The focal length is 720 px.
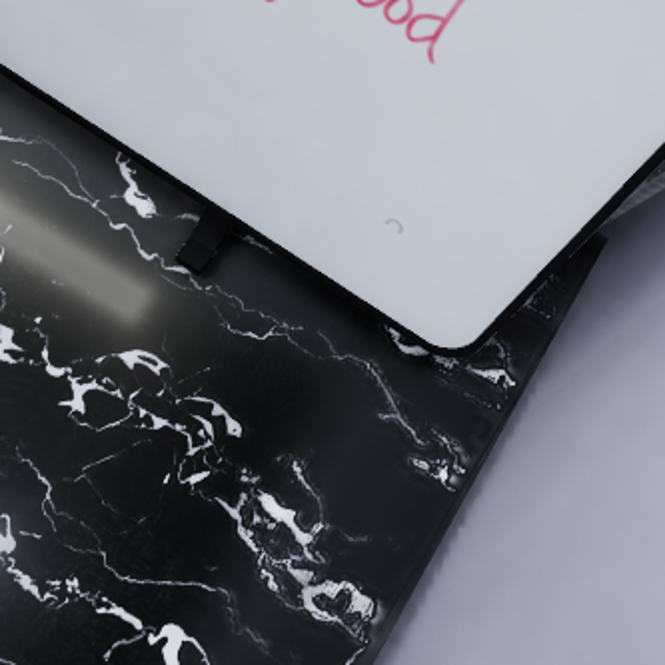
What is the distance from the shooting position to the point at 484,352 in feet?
1.401

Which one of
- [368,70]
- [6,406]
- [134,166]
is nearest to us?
[368,70]

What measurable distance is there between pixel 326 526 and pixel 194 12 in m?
0.261

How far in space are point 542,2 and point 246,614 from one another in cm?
31.5

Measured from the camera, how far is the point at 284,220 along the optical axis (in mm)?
383

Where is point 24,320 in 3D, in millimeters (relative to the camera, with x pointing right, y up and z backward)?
(-164, 6, -386)

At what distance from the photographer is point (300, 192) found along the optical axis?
1.212 ft

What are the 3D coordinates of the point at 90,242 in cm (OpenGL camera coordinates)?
(-13.3, 4.8, -40.0)

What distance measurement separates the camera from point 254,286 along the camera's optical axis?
0.411 meters

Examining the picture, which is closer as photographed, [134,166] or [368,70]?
[368,70]

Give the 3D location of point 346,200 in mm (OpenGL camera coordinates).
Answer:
(7, 64, -363)

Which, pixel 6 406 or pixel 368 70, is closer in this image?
pixel 368 70

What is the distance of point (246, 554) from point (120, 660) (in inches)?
3.28

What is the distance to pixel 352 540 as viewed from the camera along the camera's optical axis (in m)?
0.393

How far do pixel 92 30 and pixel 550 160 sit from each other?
222 mm

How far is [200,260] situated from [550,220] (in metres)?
0.182

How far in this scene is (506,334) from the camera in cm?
43.1

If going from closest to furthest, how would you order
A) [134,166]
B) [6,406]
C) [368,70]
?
[368,70], [6,406], [134,166]

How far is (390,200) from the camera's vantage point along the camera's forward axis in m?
0.354

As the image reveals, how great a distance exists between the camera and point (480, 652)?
31.0cm

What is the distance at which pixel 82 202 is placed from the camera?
40.3 centimetres

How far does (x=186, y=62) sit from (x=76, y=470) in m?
0.211
